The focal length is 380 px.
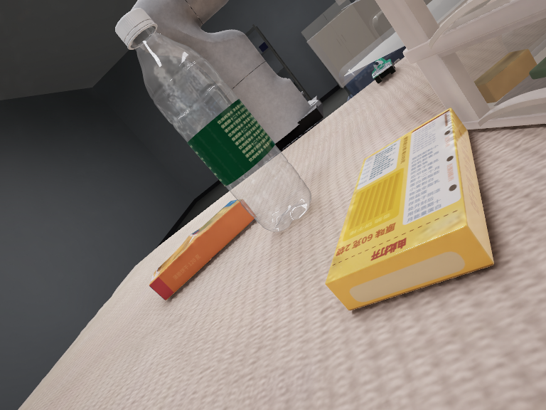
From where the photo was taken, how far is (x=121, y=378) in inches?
13.76

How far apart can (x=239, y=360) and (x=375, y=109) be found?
38.5 cm

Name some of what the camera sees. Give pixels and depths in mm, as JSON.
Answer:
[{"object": "orange box", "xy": [182, 263], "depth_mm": 446}, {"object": "clear water bottle", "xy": [234, 138], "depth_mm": 328}, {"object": "yellow box", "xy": [434, 208], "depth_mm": 171}]

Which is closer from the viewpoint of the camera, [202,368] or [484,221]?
[484,221]

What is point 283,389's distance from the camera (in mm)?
182

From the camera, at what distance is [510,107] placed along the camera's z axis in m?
0.217

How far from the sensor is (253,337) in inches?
9.50

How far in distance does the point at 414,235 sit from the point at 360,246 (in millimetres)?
32

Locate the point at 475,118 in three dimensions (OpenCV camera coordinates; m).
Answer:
(0.133, -0.057, 0.249)

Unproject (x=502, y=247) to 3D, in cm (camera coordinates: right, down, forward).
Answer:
(9.5, 1.8, 15.8)

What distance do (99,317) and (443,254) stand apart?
657mm

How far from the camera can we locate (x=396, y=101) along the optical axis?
0.467 meters

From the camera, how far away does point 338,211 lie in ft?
1.024

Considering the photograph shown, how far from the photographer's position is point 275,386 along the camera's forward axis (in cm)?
18.7

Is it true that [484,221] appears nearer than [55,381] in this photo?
Yes

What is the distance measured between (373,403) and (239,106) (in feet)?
0.859

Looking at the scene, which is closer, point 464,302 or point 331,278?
point 464,302

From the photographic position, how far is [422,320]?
0.512ft
